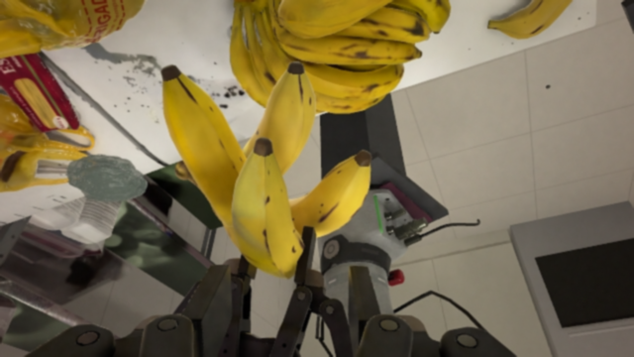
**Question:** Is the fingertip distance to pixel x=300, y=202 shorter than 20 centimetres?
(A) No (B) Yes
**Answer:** B

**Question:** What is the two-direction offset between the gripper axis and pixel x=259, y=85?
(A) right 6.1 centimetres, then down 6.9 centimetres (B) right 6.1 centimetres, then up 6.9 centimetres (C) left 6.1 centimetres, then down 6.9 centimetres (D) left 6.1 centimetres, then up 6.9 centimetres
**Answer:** D

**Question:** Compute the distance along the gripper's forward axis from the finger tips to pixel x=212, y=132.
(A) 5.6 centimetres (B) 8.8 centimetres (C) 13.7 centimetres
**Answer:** B

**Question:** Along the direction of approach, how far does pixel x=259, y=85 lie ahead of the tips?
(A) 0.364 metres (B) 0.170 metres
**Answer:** A

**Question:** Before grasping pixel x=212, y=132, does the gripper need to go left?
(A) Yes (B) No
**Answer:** A

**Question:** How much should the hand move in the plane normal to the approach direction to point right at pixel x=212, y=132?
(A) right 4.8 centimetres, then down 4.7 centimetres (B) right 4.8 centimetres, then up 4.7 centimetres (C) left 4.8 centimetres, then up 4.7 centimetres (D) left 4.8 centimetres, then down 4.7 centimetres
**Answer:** C

